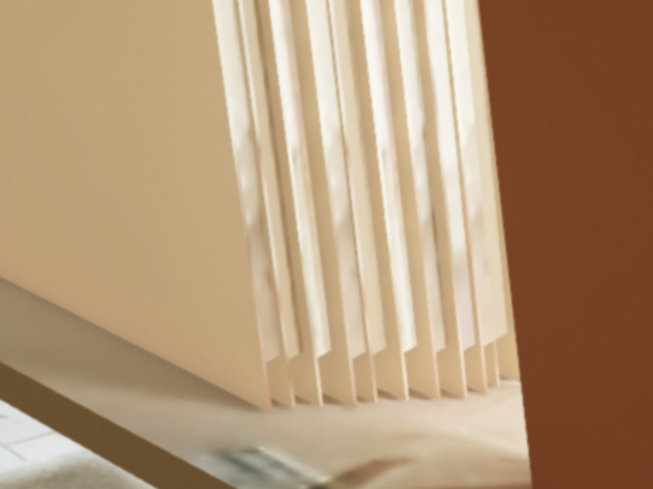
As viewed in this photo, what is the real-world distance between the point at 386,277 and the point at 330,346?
0.064 metres

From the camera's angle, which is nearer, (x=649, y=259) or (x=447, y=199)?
(x=649, y=259)

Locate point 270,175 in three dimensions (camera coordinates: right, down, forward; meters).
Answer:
(-0.037, -0.046, 1.037)

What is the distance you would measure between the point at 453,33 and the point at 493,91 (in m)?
0.197

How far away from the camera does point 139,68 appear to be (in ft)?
3.494

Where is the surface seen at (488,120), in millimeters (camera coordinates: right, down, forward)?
(114, -87, 1085)

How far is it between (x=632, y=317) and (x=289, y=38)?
0.307 meters

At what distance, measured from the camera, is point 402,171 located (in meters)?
1.062

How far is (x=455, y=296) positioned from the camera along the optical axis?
1.101m

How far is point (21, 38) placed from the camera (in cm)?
117.6

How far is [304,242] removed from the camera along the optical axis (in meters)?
1.060

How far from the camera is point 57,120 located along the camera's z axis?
3.869 feet

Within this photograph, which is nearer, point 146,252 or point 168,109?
point 168,109

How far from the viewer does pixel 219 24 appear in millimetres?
980

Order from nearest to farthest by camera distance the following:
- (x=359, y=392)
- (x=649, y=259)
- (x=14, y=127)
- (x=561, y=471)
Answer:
1. (x=649, y=259)
2. (x=561, y=471)
3. (x=359, y=392)
4. (x=14, y=127)

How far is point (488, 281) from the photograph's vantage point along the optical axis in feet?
3.671

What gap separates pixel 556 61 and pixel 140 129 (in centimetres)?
38.5
